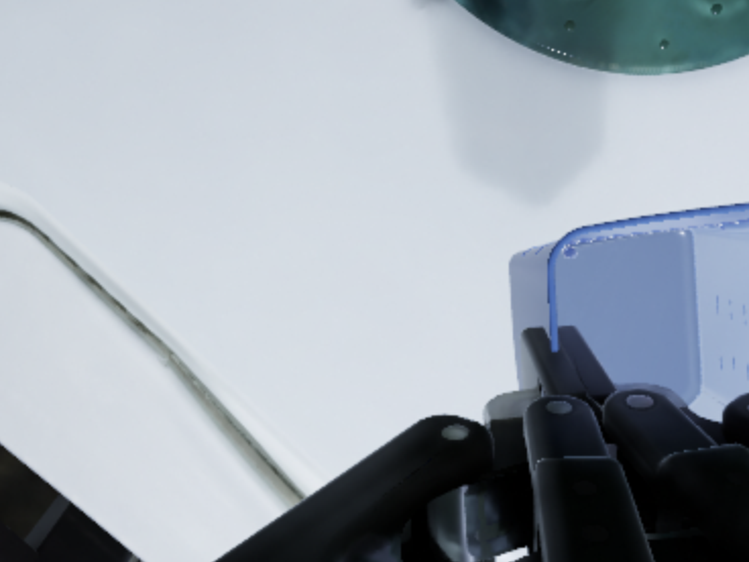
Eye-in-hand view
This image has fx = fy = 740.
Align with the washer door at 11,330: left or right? Left
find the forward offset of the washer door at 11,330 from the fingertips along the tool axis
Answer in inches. 6.0in
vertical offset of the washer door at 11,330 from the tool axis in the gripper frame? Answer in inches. 1.9in down
